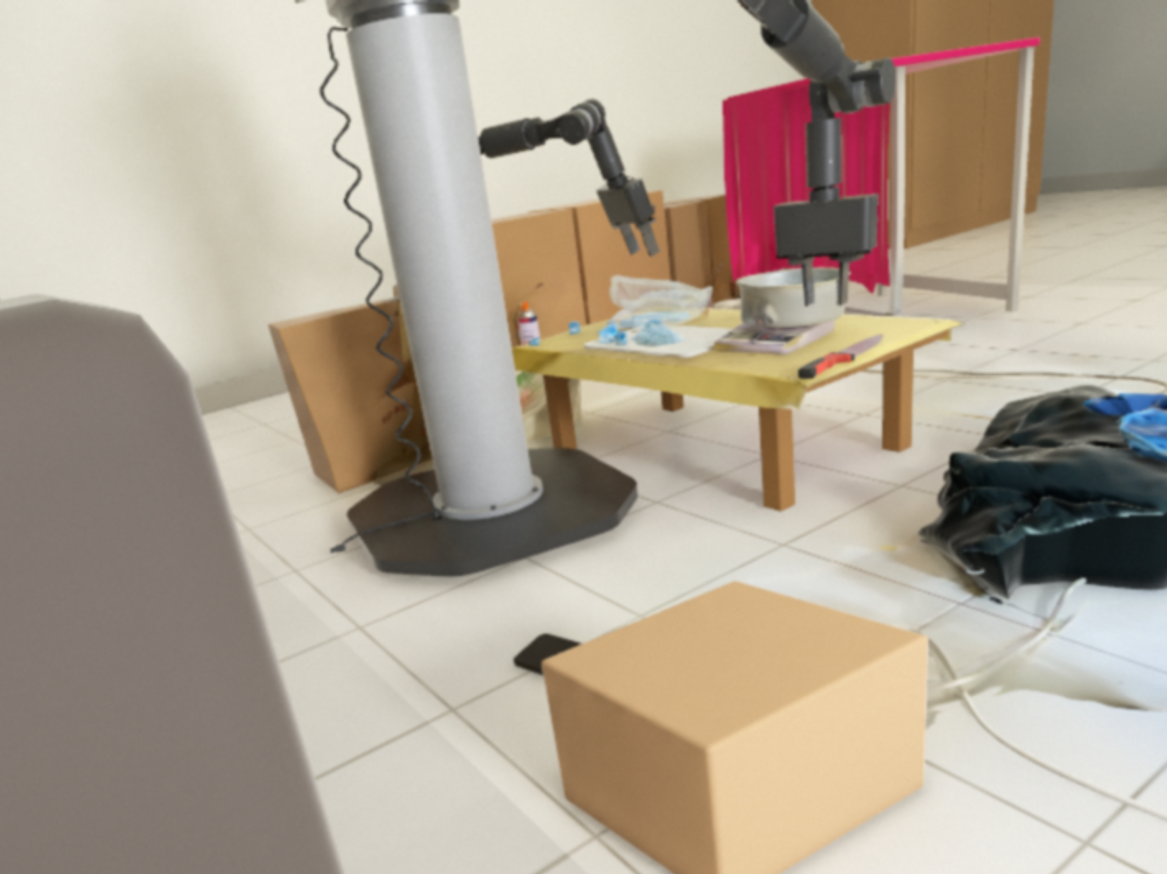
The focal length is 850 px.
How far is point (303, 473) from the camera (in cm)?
210.8
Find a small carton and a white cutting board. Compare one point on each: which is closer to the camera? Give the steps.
Small carton: at (795, 733), depth ≈ 70.7 cm
White cutting board: at (693, 341), depth ≈ 164.6 cm
Depths: 70.7 < 164.6
Answer: small carton
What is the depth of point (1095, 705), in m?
0.896
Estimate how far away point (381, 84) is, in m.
1.288
